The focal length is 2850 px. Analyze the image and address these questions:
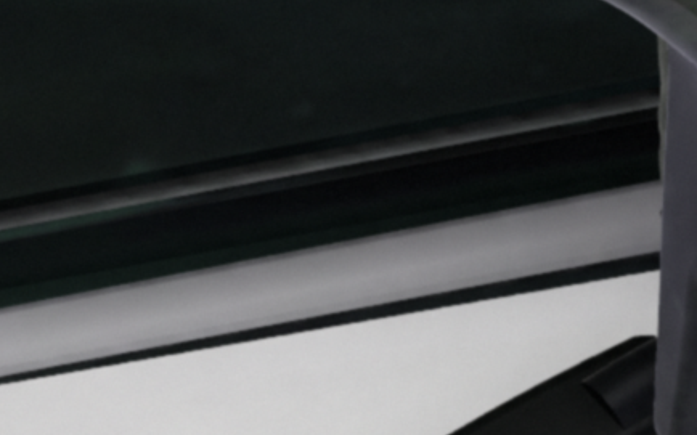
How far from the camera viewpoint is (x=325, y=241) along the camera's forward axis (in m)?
0.369

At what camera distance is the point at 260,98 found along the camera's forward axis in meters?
0.364

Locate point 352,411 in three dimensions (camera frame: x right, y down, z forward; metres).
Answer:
(0.000, 0.023, 0.342)

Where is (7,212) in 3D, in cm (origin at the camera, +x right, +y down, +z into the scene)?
(-4.4, -0.1, 37.2)

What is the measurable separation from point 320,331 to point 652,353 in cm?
8.2

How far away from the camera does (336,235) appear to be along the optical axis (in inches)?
14.51

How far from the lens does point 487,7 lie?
0.361m

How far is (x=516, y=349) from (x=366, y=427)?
0.066 feet

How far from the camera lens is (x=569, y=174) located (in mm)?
360

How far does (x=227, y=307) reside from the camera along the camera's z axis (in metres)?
0.366

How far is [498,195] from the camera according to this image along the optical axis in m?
0.363

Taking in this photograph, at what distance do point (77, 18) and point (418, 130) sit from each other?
0.168ft

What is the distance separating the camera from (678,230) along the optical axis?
203 millimetres

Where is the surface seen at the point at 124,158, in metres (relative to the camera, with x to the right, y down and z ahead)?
(-0.028, -0.008, 0.366)

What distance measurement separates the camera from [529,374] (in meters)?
0.337

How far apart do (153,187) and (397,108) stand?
0.034 m

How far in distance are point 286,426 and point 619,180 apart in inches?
2.12
